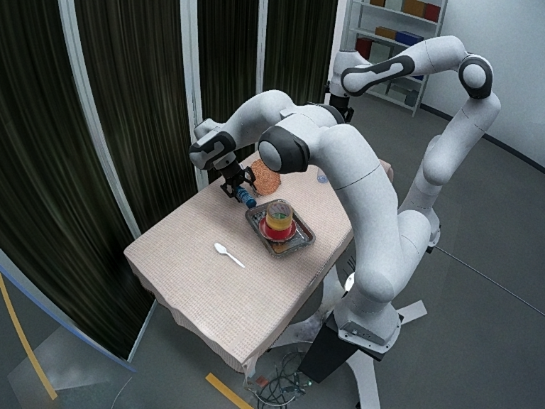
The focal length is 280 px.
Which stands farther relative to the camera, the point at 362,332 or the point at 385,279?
the point at 362,332

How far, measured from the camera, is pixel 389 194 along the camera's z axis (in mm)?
507

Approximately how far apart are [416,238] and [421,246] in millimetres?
22

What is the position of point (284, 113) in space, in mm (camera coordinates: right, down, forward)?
(25, -197, 594)

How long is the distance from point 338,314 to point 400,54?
0.81 metres

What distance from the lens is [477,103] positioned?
2.092ft

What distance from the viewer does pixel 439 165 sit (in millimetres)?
761

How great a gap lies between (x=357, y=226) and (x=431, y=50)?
0.59 m

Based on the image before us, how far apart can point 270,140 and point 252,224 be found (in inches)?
21.85

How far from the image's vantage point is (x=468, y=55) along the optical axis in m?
0.62

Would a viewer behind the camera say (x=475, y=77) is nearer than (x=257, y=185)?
Yes

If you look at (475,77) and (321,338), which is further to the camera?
(321,338)

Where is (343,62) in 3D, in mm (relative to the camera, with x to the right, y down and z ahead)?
(249, -495, 885)

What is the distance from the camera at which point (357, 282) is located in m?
0.52

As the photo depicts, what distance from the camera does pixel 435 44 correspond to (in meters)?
0.64

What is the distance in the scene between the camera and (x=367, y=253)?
513 millimetres

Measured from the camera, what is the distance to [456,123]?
0.72 m
